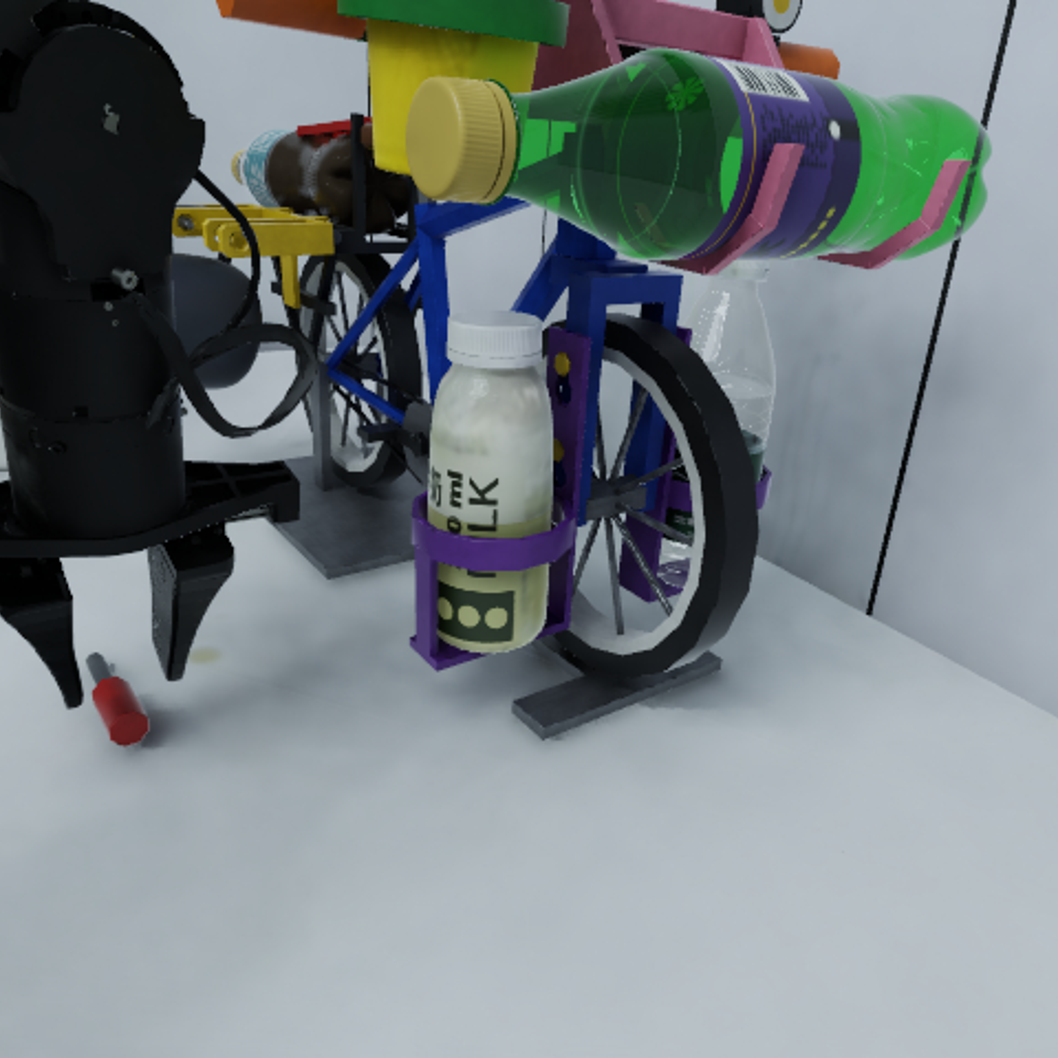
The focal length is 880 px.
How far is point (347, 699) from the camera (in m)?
0.433
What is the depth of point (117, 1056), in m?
0.261
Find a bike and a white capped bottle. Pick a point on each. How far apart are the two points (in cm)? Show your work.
Bike: at (662, 380), depth ≈ 37.3 cm
White capped bottle: at (474, 483), depth ≈ 36.2 cm
Gap in the image plane ≈ 9.0 cm
Depth gap = 37.3 - 36.2 = 1.1 cm
Straight-line distance = sqrt(gap in the image plane^2 + depth gap^2) = sqrt(9.0^2 + 1.1^2) = 9.1 cm
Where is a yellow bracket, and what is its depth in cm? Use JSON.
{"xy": [287, 241], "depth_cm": 52.0}
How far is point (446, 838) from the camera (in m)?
0.351
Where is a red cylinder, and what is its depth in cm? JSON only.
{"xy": [115, 715], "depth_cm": 37.9}
